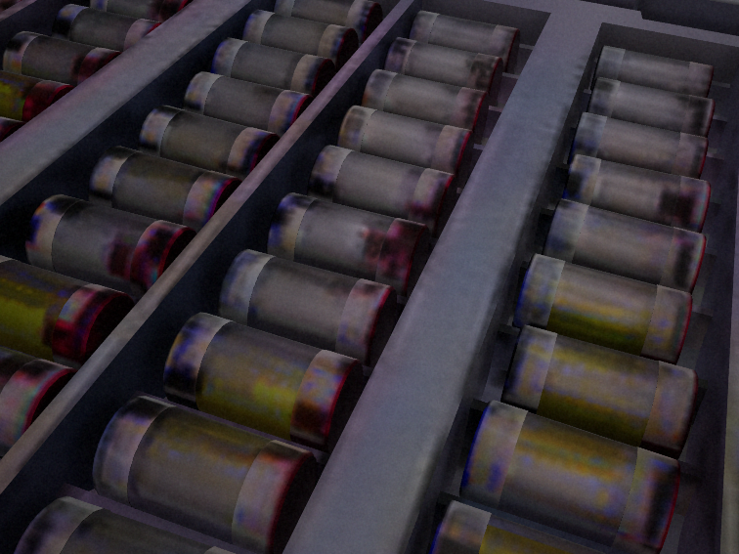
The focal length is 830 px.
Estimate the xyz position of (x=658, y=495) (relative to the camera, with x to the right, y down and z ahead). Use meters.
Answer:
(0.047, 0.035, 0.134)

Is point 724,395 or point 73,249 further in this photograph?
point 73,249

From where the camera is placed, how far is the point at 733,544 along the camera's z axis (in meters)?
0.12

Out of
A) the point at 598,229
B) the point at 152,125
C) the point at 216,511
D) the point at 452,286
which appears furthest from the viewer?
the point at 152,125

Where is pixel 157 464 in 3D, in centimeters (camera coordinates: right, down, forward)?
(-3.5, 3.1, 13.6)

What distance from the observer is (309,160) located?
0.709 ft

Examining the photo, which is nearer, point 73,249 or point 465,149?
point 73,249

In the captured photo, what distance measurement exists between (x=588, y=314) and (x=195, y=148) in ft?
0.35

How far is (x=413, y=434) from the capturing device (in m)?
0.14

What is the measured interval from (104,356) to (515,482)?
0.07 metres

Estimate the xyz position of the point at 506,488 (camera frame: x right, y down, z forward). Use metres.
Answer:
(0.023, 0.036, 0.140)

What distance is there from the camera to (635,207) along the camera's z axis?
0.20 m

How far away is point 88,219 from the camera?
0.593 ft

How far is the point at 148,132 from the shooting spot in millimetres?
214

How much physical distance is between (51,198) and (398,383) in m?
0.09

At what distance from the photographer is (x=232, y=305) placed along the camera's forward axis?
0.17 metres

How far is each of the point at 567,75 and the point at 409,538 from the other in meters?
0.16

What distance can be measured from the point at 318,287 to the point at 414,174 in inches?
1.84

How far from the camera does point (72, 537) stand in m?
0.12

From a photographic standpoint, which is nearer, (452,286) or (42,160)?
(452,286)

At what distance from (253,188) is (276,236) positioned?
0.042ft

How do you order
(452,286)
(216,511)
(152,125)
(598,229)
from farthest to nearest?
(152,125)
(598,229)
(452,286)
(216,511)

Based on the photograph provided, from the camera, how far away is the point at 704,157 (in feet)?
0.70
